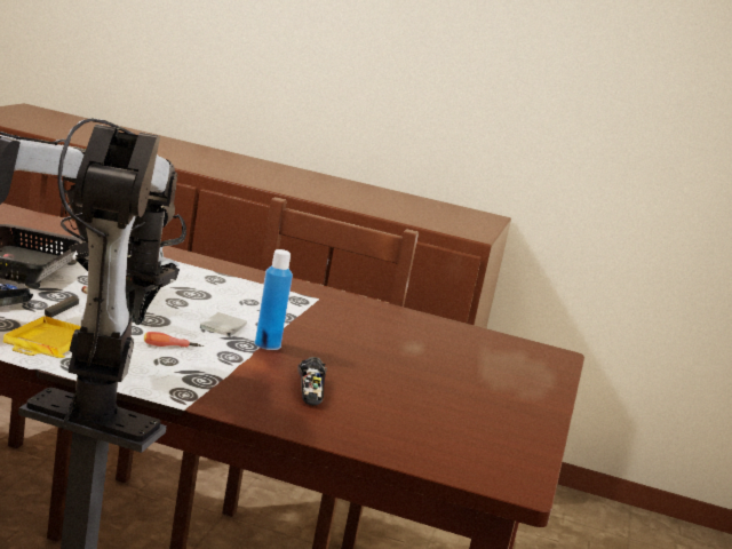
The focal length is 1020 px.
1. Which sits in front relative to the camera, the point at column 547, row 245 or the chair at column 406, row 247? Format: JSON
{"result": "chair at column 406, row 247"}
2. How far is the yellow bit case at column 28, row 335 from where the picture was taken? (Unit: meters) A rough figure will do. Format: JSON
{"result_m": 1.8}
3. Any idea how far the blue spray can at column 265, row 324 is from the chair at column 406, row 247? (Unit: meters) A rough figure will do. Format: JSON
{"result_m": 0.7}
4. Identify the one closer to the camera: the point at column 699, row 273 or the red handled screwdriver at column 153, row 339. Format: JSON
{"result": "red handled screwdriver at column 153, row 339"}
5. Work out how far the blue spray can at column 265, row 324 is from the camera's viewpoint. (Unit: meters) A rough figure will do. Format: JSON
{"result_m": 2.0}
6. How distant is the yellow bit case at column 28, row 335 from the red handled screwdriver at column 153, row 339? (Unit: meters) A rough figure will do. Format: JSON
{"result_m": 0.2}
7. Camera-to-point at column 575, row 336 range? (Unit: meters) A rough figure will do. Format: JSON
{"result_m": 3.4}
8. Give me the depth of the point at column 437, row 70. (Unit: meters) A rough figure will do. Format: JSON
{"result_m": 3.3}
